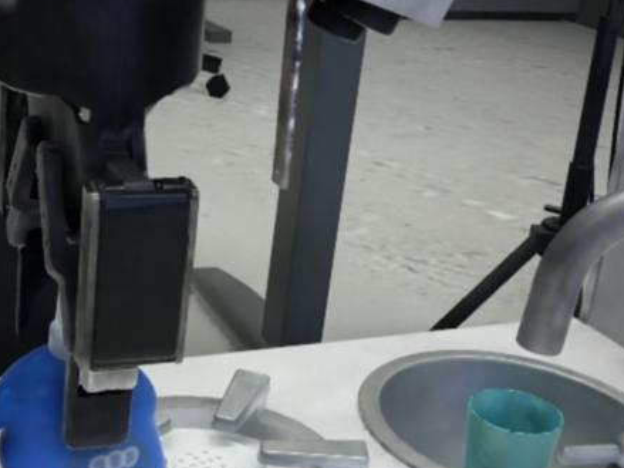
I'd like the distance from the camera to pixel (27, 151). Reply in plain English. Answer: 42.7 centimetres.
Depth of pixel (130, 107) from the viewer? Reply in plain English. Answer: Somewhere near 38.6 centimetres.
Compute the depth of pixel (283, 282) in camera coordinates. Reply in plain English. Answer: About 161.9 centimetres from the camera.
